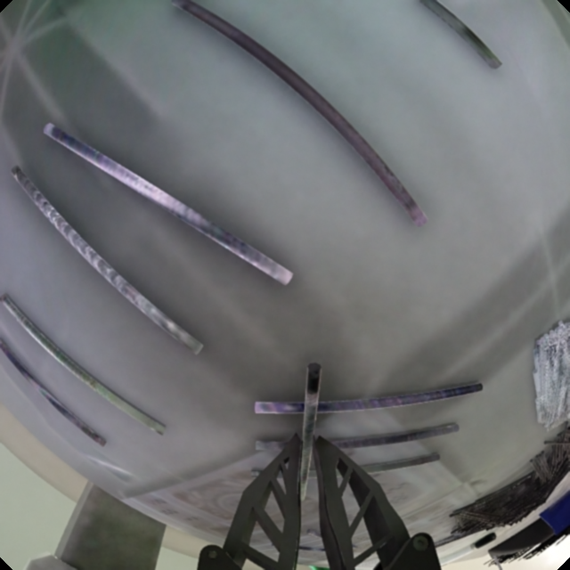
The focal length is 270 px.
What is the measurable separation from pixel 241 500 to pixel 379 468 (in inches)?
3.64

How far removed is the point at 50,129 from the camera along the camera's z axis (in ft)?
0.205

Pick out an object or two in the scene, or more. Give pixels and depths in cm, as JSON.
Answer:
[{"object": "thin rod", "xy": [310, 430], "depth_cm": 10.0}]

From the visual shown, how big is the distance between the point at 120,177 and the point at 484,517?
1.565 feet

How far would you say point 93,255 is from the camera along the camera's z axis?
3.20 inches

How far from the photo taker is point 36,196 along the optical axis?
0.234 ft

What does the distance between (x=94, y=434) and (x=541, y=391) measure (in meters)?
0.291

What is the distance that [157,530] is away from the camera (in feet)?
0.630

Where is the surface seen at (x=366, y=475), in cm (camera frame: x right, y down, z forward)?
(3.1, 7.3, 8.3)

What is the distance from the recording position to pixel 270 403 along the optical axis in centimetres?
10.7

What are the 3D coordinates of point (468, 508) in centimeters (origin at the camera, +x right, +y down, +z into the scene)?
(20.8, 25.5, 18.3)

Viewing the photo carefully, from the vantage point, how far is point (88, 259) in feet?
0.266

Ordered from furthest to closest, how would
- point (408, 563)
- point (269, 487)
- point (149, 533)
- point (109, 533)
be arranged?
point (149, 533) → point (109, 533) → point (269, 487) → point (408, 563)

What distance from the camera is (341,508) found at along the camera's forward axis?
0.223ft

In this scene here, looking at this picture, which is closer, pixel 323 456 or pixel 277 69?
pixel 277 69

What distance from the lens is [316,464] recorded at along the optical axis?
9.5 centimetres

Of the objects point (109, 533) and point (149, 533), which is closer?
point (109, 533)

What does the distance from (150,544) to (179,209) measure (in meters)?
0.339
